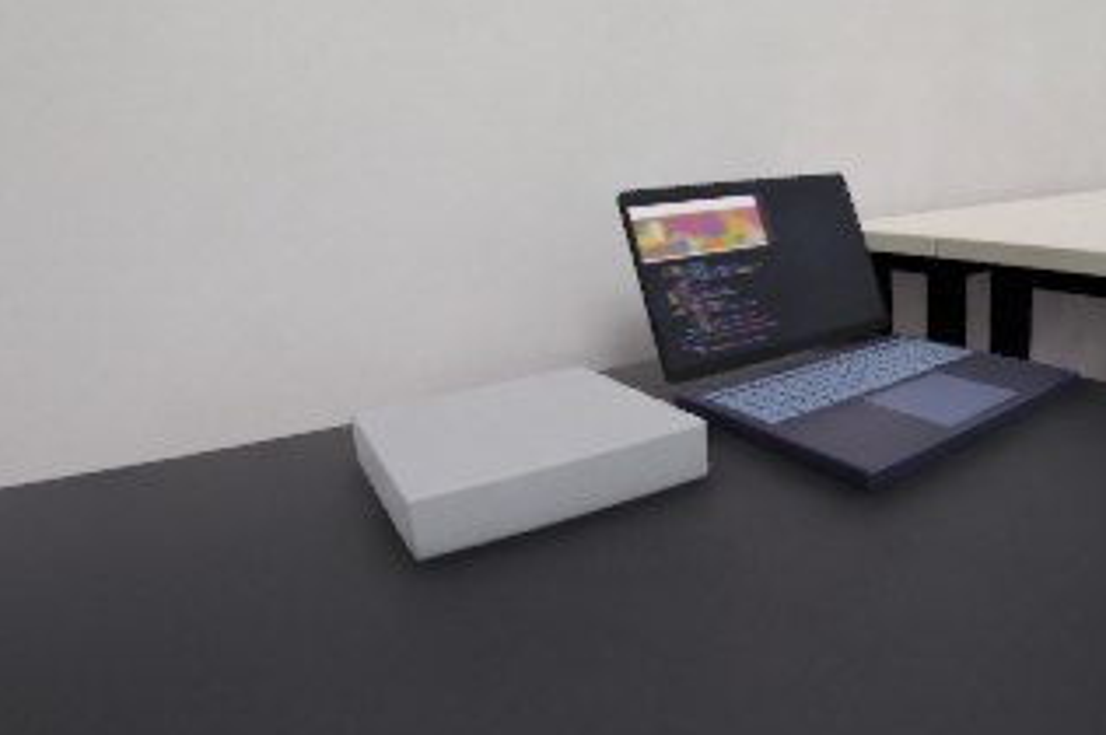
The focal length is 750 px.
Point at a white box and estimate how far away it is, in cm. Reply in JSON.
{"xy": [484, 477], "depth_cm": 45.2}
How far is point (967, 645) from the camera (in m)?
0.30
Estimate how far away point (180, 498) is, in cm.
53.1
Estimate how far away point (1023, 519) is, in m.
0.41
